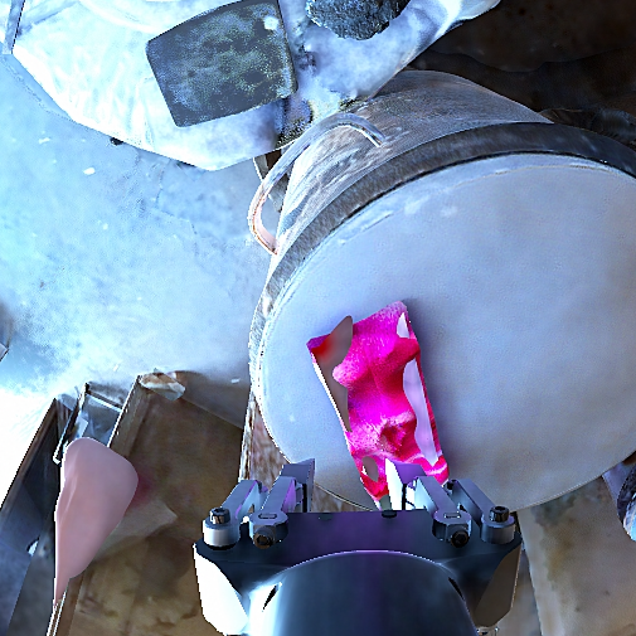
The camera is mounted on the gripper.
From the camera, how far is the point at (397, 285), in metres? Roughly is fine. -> I'd estimate 0.26 metres.
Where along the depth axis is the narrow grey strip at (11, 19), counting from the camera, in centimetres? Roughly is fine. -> Roughly 36 centimetres.
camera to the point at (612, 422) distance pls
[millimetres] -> 331 millimetres.
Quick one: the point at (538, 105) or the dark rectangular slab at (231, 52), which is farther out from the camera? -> The point at (538, 105) is the more distant one.
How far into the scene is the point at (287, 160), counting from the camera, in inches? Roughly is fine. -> Its depth is about 13 inches.
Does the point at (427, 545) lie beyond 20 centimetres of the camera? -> no
